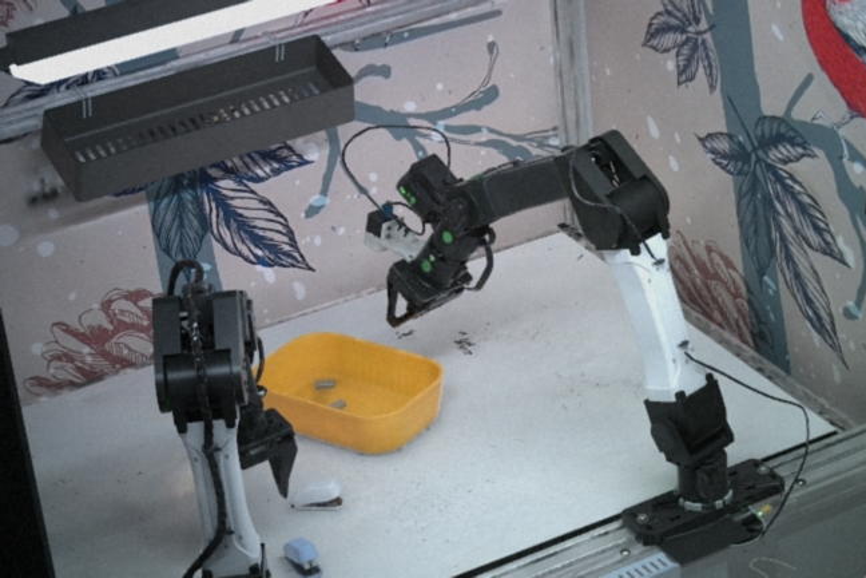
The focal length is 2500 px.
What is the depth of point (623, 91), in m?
3.53
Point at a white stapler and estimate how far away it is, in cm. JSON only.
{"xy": [329, 497], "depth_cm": 308.8}
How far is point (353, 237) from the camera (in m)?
3.60
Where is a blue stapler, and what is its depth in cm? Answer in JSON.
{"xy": [304, 554], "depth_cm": 295.6}
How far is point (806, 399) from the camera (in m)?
3.33
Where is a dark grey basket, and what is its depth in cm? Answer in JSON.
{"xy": [118, 167], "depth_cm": 317.1}
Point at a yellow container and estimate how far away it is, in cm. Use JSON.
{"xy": [405, 404], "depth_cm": 318.1}
